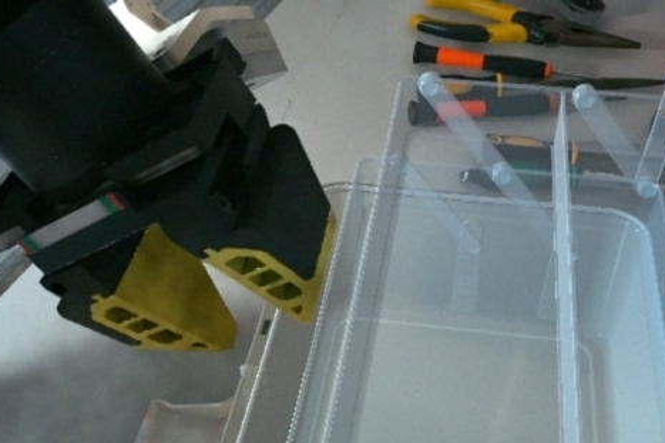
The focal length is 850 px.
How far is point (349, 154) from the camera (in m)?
0.52
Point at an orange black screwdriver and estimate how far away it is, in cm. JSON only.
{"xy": [499, 61], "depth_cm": 58.3}
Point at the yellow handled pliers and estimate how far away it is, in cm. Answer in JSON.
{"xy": [531, 30], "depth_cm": 61.4}
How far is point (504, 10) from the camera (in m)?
0.64
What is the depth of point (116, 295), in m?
0.29
